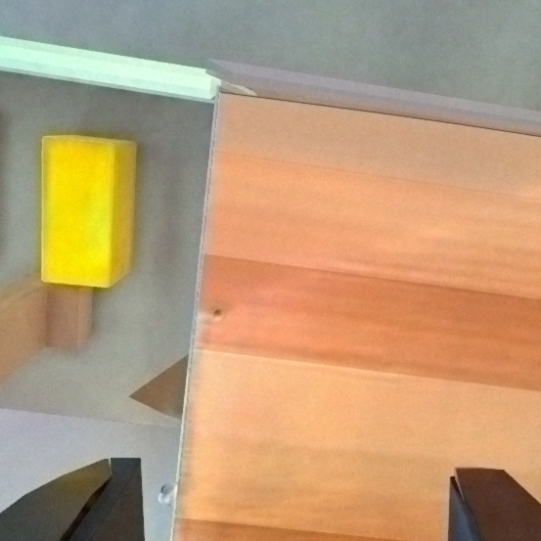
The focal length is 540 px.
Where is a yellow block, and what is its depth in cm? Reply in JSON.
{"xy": [84, 176], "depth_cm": 21.7}
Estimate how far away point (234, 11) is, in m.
0.651
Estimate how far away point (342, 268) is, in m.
0.163
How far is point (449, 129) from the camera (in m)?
0.156
